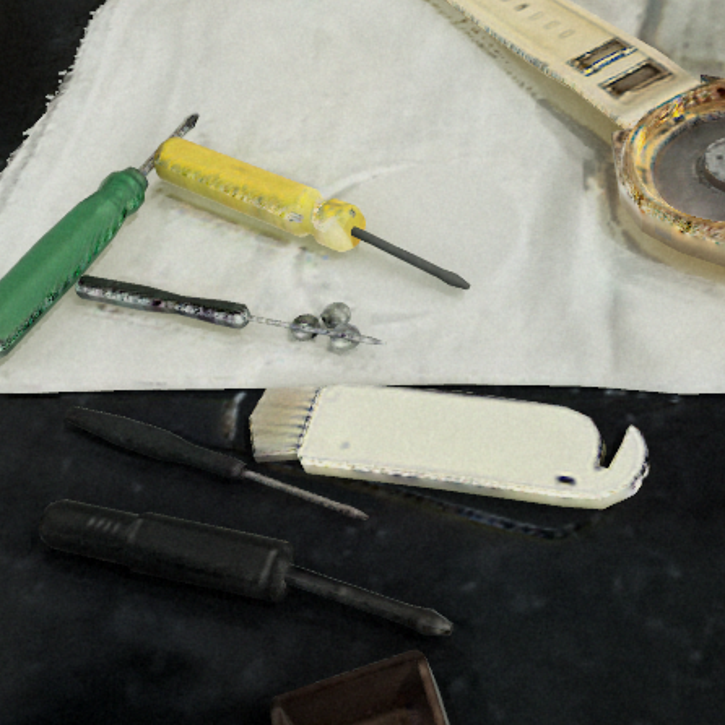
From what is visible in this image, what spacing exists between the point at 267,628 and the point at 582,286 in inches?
3.99

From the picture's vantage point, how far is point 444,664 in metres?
0.212

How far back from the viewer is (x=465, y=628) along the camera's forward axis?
0.708 ft

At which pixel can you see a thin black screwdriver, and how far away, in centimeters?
(169,442), 25.2 centimeters

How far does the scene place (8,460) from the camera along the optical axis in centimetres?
26.7

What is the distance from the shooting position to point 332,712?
207 millimetres

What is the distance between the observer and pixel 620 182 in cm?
26.1

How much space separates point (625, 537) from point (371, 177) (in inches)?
4.74

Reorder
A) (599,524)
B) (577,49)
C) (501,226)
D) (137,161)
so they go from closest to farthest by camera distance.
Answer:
(599,524) → (501,226) → (577,49) → (137,161)

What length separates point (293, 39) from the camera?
34.4 centimetres

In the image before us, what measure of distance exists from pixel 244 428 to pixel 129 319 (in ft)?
0.152

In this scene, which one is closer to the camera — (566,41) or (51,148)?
(566,41)

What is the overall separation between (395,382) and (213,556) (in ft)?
0.189

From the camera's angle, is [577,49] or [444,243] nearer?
[444,243]

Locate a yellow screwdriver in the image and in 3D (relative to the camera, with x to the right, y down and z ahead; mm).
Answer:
(306, 210), at (-13, -36, 279)

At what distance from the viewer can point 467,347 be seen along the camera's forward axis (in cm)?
25.5

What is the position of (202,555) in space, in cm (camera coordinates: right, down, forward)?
(-3.1, 3.7, 22.5)

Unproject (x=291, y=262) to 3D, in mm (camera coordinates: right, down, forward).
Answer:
(-17, -24, 284)

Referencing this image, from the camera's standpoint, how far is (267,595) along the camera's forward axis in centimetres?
22.1
